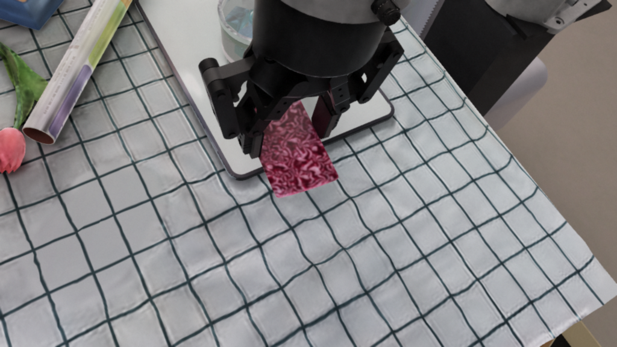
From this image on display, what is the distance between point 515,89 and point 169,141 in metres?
0.958

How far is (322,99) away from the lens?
354mm

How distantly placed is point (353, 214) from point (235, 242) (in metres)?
0.131

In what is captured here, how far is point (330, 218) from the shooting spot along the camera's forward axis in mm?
487

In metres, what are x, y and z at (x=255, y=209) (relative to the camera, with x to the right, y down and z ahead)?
(-0.056, 0.039, 0.476)

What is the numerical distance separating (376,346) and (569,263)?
250 mm

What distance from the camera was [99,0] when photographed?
1.747 feet

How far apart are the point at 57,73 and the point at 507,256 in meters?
0.529

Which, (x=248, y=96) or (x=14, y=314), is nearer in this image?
(x=248, y=96)

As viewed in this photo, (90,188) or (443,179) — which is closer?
(90,188)

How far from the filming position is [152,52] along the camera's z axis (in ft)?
1.806

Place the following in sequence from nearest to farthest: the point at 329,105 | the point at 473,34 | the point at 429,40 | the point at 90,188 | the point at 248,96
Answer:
the point at 248,96, the point at 329,105, the point at 90,188, the point at 473,34, the point at 429,40

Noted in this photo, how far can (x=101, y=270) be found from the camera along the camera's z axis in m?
0.423

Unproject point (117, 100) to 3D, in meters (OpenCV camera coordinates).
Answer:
(-0.218, -0.084, 0.512)

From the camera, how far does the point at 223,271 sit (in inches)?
17.35

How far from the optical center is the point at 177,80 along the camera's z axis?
531 mm

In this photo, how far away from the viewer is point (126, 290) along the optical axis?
41.7 centimetres
